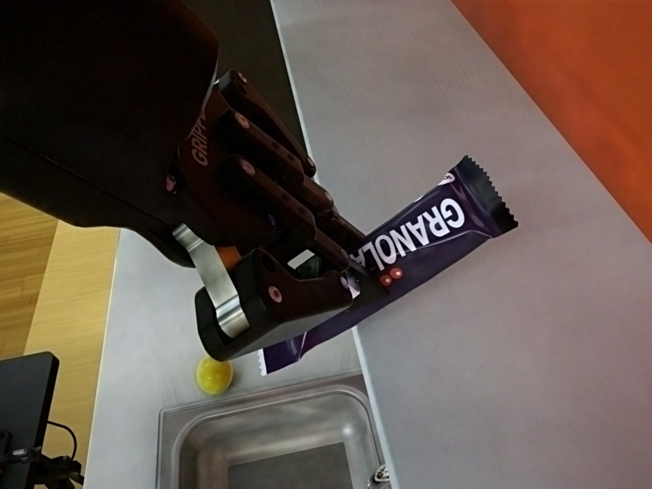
(1) Find the distance between the yellow lemon near (215, 381) and the camera.
Solution: roughly 77.4 centimeters
(2) what's the real distance pixel (302, 307) to the snack bar near (444, 240)
Solution: roughly 8.9 centimeters
(3) What margin of depth does pixel (610, 97) have over the snack bar near (444, 240)?
Solution: roughly 11.7 centimeters
(4) Where along the depth axis is pixel (321, 9), counting from the camera?
Solution: roughly 55.9 centimeters
(5) what is distance of pixel (513, 190) to the camera
Solution: roughly 35.1 centimeters
